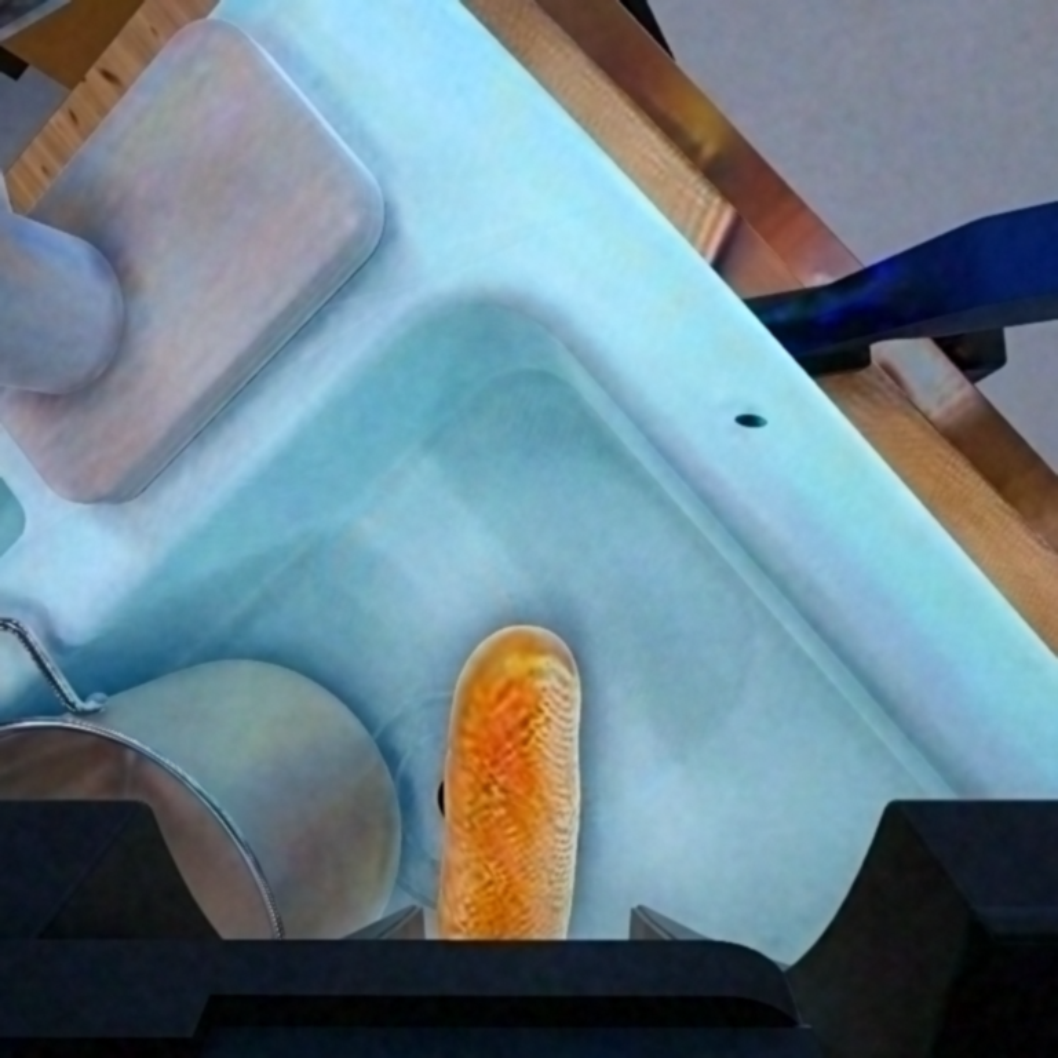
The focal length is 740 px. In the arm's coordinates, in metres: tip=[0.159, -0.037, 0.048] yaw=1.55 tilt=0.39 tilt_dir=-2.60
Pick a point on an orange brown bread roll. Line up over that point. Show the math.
Orange brown bread roll: pixel (517, 712)
Going straight down, the gripper lands at: (546, 874)
Offset right in the picture ≈ -0.006 m
Offset up in the picture ≈ 0.037 m
Picture right, in the arm's axes = (cos(yaw), sin(yaw)) = (cos(1.55), sin(1.55)) = (0.021, 1.000)
Picture up, in the arm's axes = (-sin(yaw), cos(yaw)) = (-1.000, 0.021)
Move = offset right × picture right + offset up × picture up = -0.006 × (0.021, 1.000) + 0.037 × (-1.000, 0.021) = (-0.037, -0.005) m
Goal = tip + move = (0.159, -0.037) + (-0.037, -0.005) = (0.122, -0.042) m
Distance to move = √((-0.037)² + (-0.005)²) = 0.037 m
Already lined up (within 0.02 m)? 0.037 ≥ 0.02, so no
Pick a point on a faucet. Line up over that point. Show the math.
Faucet: pixel (181, 200)
Going straight down, the gripper lands at: (546, 874)
Offset right in the picture ≈ -0.059 m
Offset up in the picture ≈ 0.139 m
Picture right, in the arm's axes = (cos(yaw), sin(yaw)) = (cos(1.55), sin(1.55)) = (0.021, 1.000)
Picture up, in the arm's axes = (-sin(yaw), cos(yaw)) = (-1.000, 0.021)
Move = offset right × picture right + offset up × picture up = -0.059 × (0.021, 1.000) + 0.139 × (-1.000, 0.021) = (-0.140, -0.056) m
Goal = tip + move = (0.159, -0.037) + (-0.140, -0.056) = (0.019, -0.093) m
Distance to move = √((-0.140)² + (-0.056)²) = 0.151 m
Already lined up (within 0.02 m)? 0.151 ≥ 0.02, so no
